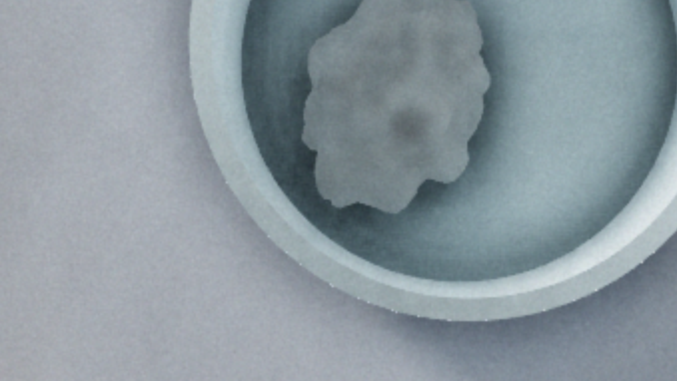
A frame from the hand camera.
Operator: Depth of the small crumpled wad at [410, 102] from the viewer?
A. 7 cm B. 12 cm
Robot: B
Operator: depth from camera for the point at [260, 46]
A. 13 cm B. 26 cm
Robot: A
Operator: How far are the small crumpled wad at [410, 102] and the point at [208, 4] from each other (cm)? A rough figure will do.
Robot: 2 cm
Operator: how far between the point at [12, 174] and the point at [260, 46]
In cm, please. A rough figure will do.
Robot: 2 cm
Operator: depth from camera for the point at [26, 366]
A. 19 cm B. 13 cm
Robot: B
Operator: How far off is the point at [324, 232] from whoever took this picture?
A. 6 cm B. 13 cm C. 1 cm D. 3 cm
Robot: B
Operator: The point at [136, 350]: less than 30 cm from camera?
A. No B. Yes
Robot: B
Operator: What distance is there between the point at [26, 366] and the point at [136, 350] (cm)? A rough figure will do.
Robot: 1 cm
